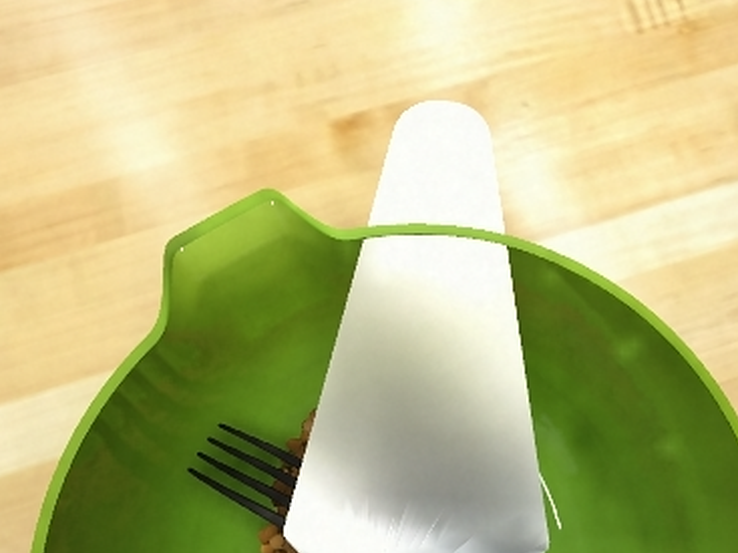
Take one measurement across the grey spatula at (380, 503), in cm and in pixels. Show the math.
True size ~ 6.0 cm
Edge pixels: (287, 517), (540, 481)
Apparent size = sqrt((540 - 287)**2 + (517 - 481)**2) = 256 px
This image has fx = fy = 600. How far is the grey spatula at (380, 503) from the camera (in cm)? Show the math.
Distance from the camera = focal length * true size / apparent size = 600 * 6.0 / 256 = 14.1 cm
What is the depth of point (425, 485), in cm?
14.1
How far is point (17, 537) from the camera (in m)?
0.228
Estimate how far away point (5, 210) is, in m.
0.248
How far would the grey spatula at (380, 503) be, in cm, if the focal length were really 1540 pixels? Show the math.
Distance from the camera = focal length * true size / apparent size = 1540 * 6.0 / 256 = 36.1 cm
